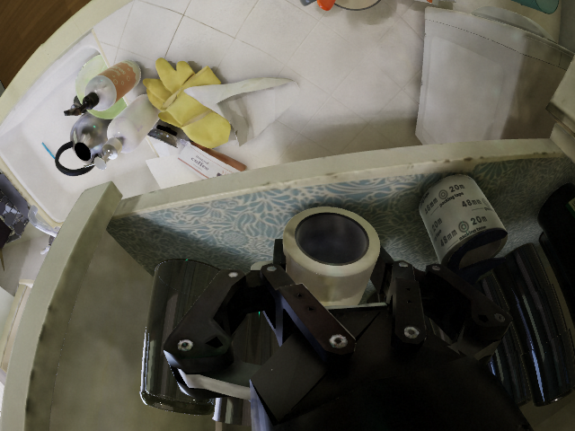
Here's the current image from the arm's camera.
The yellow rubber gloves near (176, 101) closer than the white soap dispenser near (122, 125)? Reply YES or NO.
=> NO
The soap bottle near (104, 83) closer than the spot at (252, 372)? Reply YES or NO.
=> NO
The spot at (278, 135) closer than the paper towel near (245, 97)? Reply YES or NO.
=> NO
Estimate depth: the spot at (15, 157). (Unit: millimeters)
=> About 540 mm
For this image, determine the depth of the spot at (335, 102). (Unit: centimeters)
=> About 46.6 cm
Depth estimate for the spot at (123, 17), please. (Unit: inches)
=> About 11.6 in
